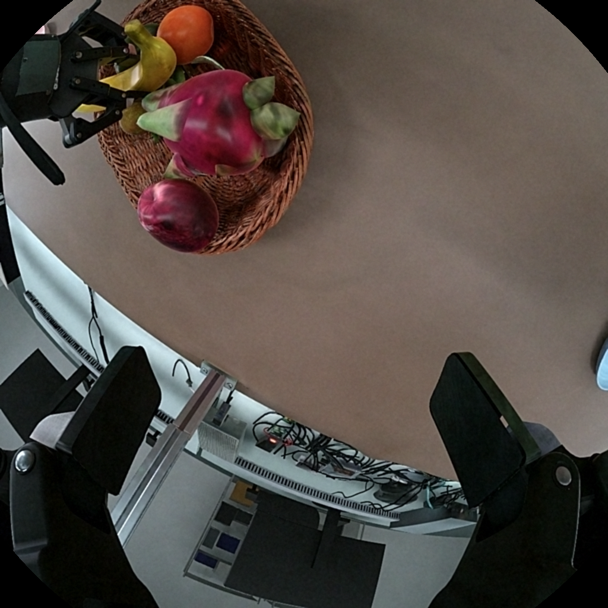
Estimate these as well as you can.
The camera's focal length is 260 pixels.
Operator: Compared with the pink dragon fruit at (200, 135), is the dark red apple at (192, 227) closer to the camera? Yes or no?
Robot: no
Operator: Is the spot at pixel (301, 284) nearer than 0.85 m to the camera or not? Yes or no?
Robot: yes
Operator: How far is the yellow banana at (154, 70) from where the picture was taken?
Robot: 0.141 m
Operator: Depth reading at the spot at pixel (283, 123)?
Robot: 0.160 m
